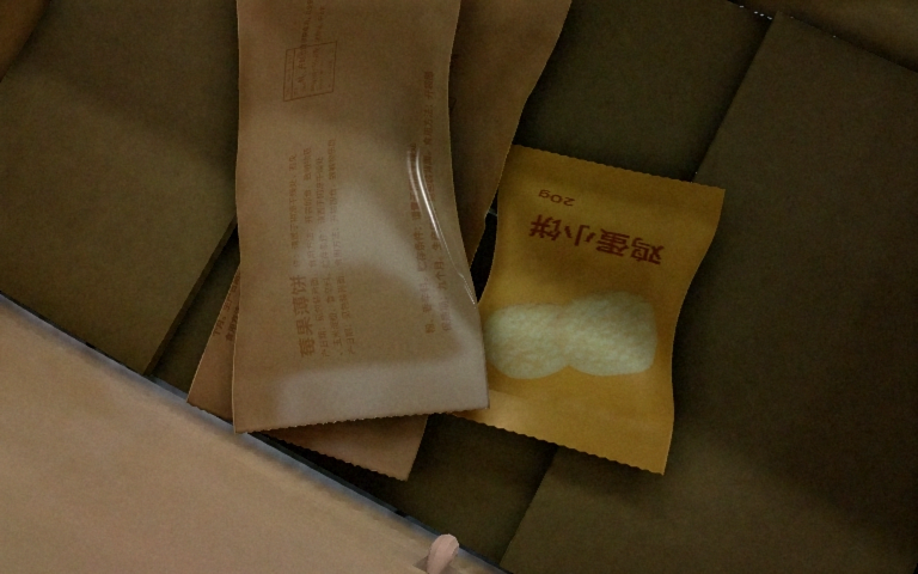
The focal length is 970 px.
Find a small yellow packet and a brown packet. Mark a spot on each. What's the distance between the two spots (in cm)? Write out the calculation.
Small yellow packet: pixel (585, 389), depth ≈ 22.0 cm
Brown packet: pixel (322, 124), depth ≈ 22.3 cm
Gap in the image plane ≈ 8.6 cm
Depth gap = 22.3 - 22.0 = 0.3 cm
Straight-line distance = √(gap in the image plane² + depth gap²) = √(8.6² + 0.3²) = 8.6 cm
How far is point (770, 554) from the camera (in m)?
0.221
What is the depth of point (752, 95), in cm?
24.2
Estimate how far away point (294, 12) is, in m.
0.239
